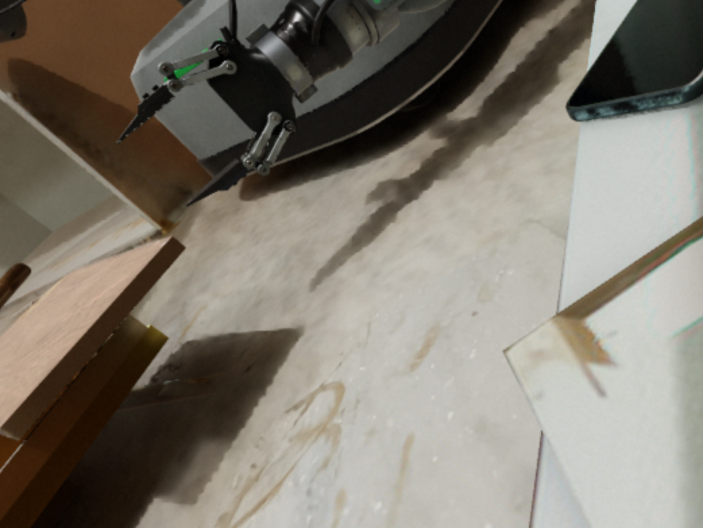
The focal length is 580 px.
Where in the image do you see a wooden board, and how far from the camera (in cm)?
(3,407), 45.0 cm

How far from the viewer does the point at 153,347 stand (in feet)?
1.871

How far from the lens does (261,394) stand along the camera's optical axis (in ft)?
1.787

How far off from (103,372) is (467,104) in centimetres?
48.4

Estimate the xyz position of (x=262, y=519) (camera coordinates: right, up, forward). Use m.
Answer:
(-0.056, -0.177, 0.418)

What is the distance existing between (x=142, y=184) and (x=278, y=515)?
0.977 meters

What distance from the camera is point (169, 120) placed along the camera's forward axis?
37.96 inches

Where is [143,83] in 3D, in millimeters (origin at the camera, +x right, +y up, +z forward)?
(-281, 258, 931)

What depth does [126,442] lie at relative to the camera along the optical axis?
2.199 ft

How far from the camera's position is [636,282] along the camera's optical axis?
0.576 feet

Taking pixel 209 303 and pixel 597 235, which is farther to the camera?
pixel 209 303

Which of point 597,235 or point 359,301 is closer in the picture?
point 597,235

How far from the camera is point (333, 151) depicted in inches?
36.87

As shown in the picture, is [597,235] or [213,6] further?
[213,6]

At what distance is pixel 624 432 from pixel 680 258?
6.4 centimetres

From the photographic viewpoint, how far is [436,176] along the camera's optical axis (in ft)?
2.051

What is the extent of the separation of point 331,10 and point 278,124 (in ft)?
0.352

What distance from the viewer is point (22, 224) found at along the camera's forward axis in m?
2.317
